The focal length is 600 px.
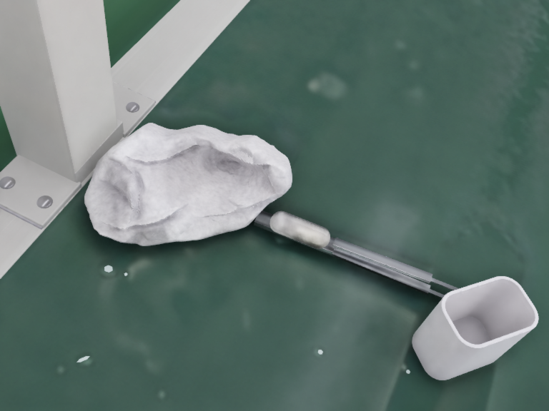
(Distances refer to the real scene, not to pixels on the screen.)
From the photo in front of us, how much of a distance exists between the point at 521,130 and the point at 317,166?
0.14 meters

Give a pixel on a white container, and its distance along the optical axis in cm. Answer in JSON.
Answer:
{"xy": [469, 327], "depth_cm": 30.4}

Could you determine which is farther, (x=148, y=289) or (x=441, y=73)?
(x=441, y=73)

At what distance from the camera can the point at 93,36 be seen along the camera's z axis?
0.27 metres

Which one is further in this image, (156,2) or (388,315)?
(156,2)

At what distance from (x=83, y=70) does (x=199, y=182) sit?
79 mm

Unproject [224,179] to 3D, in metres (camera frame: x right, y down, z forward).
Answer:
(-0.027, -0.014, 0.327)

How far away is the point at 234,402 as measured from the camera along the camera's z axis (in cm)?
26.9

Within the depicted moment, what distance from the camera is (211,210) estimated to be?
0.31 m

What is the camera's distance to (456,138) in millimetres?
383

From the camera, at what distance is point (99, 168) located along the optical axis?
0.32 metres

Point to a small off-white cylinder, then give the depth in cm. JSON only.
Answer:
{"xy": [319, 235], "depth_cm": 30.2}

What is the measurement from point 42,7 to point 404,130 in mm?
228

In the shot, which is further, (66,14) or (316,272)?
(316,272)

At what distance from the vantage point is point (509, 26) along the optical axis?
0.46m

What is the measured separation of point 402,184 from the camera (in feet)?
1.16

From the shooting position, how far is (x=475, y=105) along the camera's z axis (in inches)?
15.86

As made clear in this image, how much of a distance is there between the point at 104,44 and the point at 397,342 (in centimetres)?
20.2

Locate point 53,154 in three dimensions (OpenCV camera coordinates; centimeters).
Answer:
(-11.3, -2.6, 30.9)
